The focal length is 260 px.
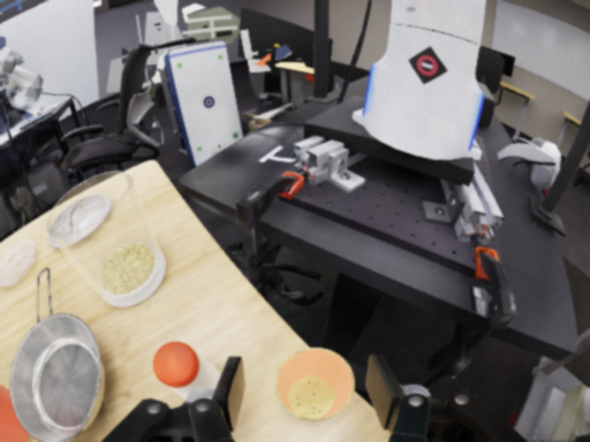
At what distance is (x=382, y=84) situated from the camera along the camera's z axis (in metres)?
0.266

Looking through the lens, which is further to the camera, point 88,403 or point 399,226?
point 399,226

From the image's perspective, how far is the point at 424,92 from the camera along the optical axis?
226 mm

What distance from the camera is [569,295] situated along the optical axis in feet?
0.629

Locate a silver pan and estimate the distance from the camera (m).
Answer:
(68,376), 0.134 m

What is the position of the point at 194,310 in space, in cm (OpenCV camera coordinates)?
(-8.6, 7.6, 20.2)

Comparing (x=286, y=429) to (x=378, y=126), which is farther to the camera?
(x=378, y=126)

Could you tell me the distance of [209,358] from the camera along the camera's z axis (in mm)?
170

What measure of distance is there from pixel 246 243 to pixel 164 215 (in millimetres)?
1003

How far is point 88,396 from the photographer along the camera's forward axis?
0.417ft

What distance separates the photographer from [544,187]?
319mm

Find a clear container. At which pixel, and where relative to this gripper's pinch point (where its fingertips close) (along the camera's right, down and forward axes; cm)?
(129, 252), offset (-13.6, -5.4, 4.9)

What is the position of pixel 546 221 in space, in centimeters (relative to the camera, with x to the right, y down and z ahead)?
(40.1, 0.1, 27.5)

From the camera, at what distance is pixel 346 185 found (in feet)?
1.021

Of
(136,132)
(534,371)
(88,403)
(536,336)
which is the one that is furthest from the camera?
(136,132)

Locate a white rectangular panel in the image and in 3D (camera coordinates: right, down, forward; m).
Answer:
(210,99), at (-0.629, -0.902, 1.713)

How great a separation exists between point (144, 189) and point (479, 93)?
0.469m

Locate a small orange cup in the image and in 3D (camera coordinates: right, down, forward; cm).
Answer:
(287,374), at (-0.4, 9.0, 13.3)

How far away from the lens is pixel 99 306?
0.639ft

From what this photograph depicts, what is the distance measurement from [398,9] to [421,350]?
1040 millimetres

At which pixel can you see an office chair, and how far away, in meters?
(131, 139), 1.220 meters

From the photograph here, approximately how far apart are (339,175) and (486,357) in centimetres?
105.6
